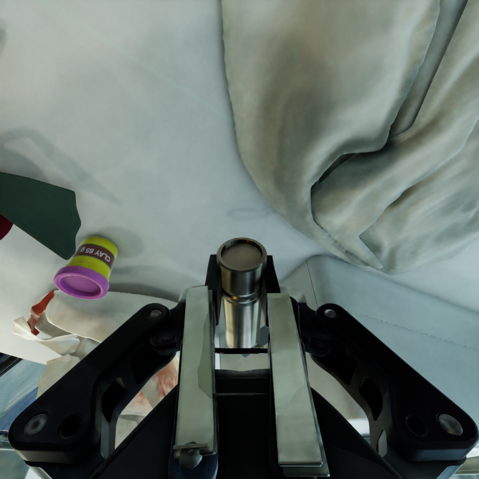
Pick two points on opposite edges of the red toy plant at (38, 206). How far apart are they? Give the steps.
Actual size ≈ 4.7 cm
Edge pixels: (30, 235), (46, 182)
Size in the image = √((46 - 30)² + (235 - 182)²) = 55 px
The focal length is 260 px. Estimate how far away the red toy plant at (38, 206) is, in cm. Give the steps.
Distance = focal length · actual size / size in the image = 260 · 4.7 / 55 = 22.2 cm
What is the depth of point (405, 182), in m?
0.182
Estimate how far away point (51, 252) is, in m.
0.312
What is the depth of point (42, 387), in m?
0.424
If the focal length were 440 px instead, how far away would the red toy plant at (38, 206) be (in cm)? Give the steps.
Distance = focal length · actual size / size in the image = 440 · 4.7 / 55 = 37.6 cm
